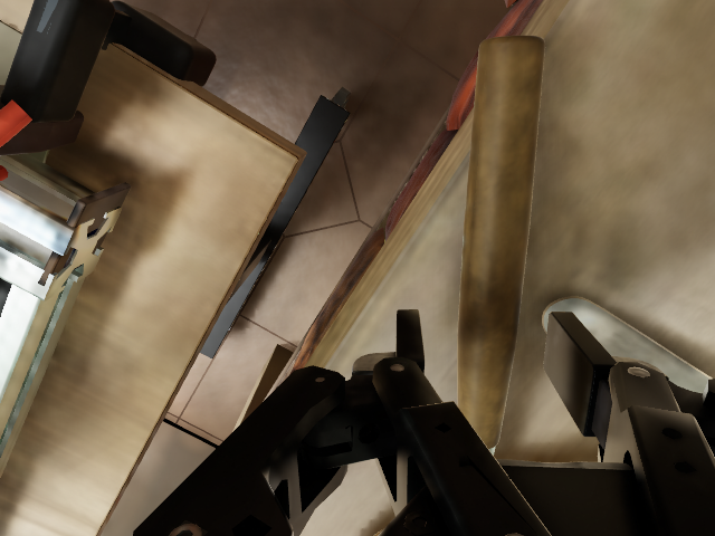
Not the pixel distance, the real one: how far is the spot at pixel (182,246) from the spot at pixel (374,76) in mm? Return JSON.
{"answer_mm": 867}
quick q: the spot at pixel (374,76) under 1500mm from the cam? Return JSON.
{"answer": true}
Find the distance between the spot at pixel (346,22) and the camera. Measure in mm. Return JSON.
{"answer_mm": 987}
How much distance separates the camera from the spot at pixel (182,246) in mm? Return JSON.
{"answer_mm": 252}
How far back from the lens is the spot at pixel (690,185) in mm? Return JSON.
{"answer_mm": 169}
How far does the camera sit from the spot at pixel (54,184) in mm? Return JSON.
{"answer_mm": 219}
